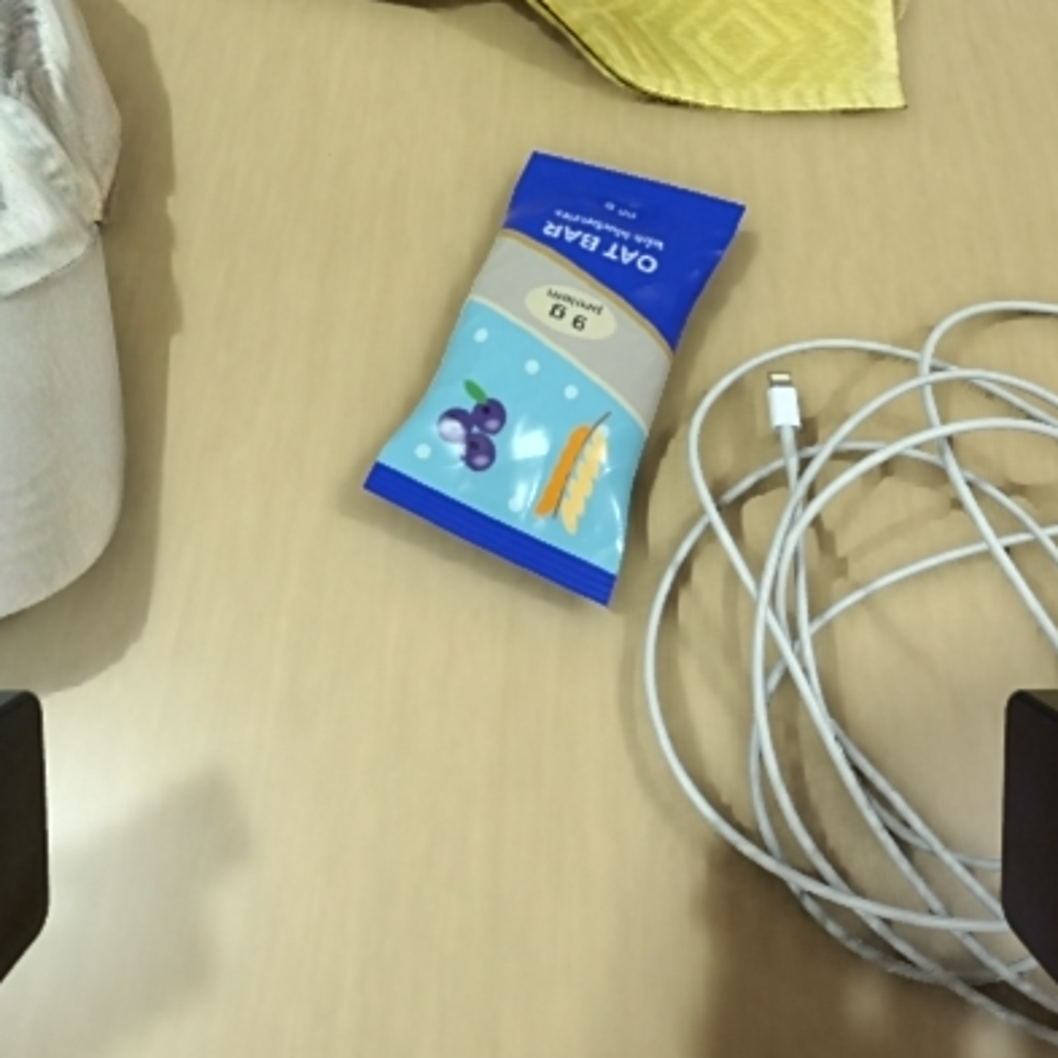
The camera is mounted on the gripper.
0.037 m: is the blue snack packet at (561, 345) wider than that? Yes
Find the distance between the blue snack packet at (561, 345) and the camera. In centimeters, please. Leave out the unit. 26.6
